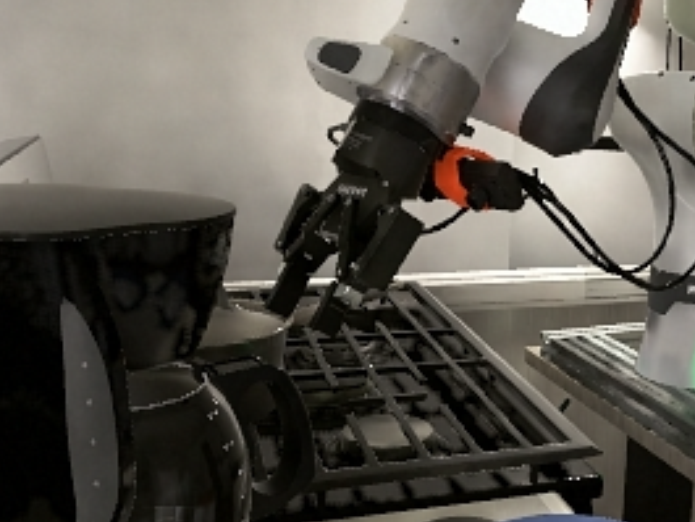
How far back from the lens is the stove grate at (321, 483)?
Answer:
It's about 0.88m away.
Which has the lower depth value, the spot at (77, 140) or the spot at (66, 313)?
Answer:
It looks like the spot at (66, 313) is nearer.
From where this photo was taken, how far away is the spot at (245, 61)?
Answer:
It's about 1.61m away.
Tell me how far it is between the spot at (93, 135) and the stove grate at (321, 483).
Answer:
Best guess: 0.90m.
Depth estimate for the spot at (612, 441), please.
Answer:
The depth is 1.86m.
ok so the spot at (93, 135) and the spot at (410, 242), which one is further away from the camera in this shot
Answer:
The spot at (93, 135) is deeper.
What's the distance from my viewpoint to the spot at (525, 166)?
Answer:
Its depth is about 1.72m.
